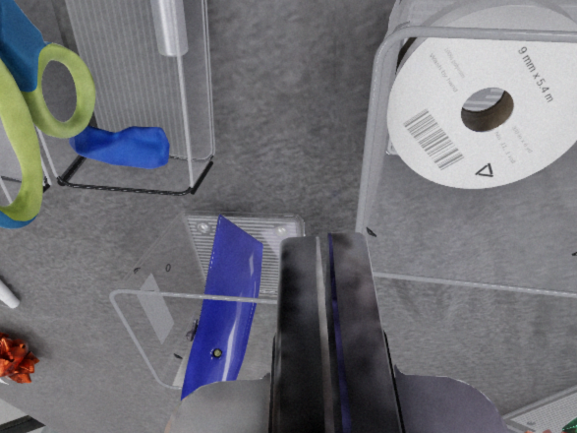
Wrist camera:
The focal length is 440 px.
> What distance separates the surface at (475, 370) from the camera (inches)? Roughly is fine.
roughly 14 inches
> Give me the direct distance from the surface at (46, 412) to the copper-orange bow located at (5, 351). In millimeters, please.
roughly 202 millimeters
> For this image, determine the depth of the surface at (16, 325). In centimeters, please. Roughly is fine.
roughly 43 centimeters
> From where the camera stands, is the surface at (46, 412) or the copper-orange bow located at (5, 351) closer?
the copper-orange bow located at (5, 351)
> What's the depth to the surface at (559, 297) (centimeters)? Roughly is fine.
roughly 28 centimeters
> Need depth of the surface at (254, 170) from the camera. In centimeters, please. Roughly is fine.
roughly 25 centimeters
